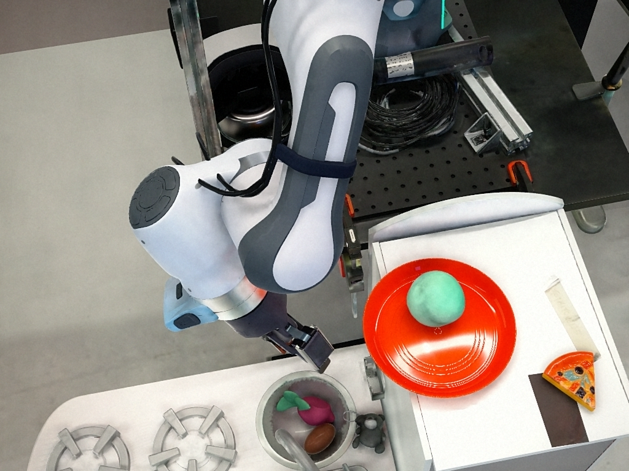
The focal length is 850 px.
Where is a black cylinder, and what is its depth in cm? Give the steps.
Position in the image: (456, 53)
Edge pixels: (427, 48), (433, 75)
Apparent size = √((433 - 427)² + (75 - 48)²) = 28 px
Real size ≈ 4.2 cm
Depth = focal length · real size / apparent size = 850 · 4.2 / 28 = 127.5 cm
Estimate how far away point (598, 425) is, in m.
0.969
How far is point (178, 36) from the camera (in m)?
1.011
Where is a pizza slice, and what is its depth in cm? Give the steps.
Position in the image: (575, 381)
Edge pixels: (566, 394), (593, 356)
Apparent size = √((593 - 566)² + (394 - 356)²) = 47 px
Real size ≈ 5.5 cm
Depth = focal length · real size / apparent size = 850 · 5.5 / 47 = 99.5 cm
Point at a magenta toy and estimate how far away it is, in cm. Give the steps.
Position in the image: (308, 406)
Edge pixels: (282, 397), (334, 420)
Apparent size = √((334 - 282)² + (420 - 397)²) = 57 px
Real size ≈ 9.5 cm
Depth = focal length · real size / apparent size = 850 · 9.5 / 57 = 141.7 cm
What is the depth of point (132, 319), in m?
1.963
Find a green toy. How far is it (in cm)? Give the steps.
Position in the image: (425, 293)
Edge pixels: (408, 307), (462, 289)
Apparent size = √((462 - 408)² + (307 - 289)²) = 57 px
Real size ≈ 6.7 cm
Depth = focal length · real size / apparent size = 850 · 6.7 / 57 = 99.9 cm
